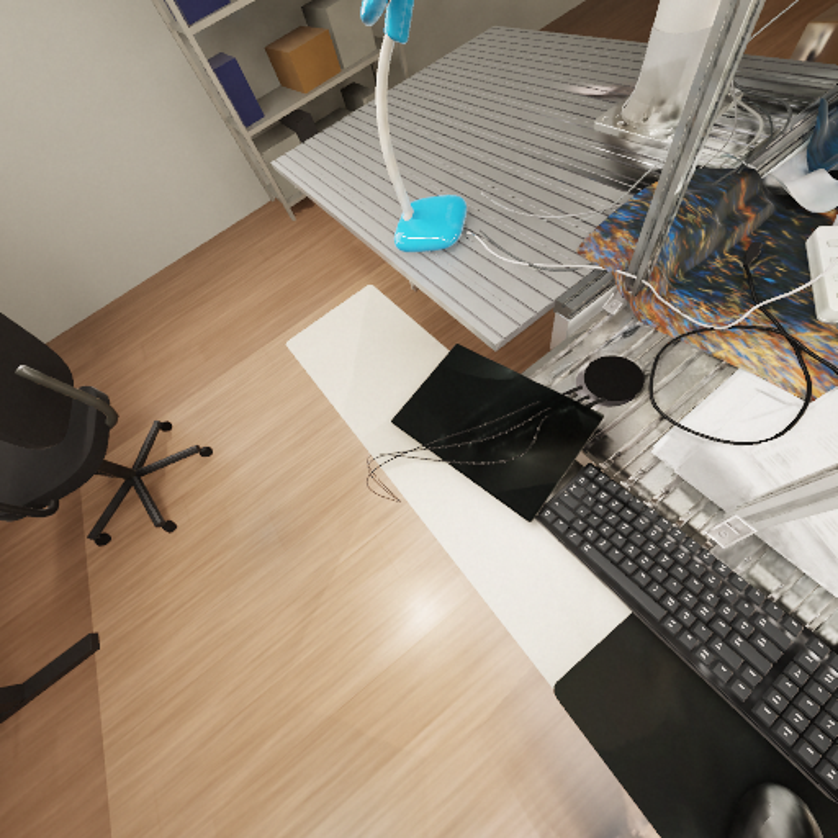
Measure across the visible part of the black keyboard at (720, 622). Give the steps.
Actual size ≈ 12.8 cm
Edge pixels: (684, 661), (754, 587)
Size in the image = √((754 - 684)² + (661 - 587)²) = 102 px
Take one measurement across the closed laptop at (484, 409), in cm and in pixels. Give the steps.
Actual size ≈ 31.2 cm
Edge pixels: (432, 372), (567, 469)
Size in the image = √((567 - 432)² + (469 - 372)²) = 166 px
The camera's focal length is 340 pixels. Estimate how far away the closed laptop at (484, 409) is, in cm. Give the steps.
Distance = focal length · actual size / size in the image = 340 · 31.2 / 166 = 63.9 cm
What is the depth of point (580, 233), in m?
0.684
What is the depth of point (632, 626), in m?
0.447
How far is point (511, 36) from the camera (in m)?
1.225
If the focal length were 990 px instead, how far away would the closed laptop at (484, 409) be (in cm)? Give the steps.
Distance = focal length · actual size / size in the image = 990 · 31.2 / 166 = 186.1 cm
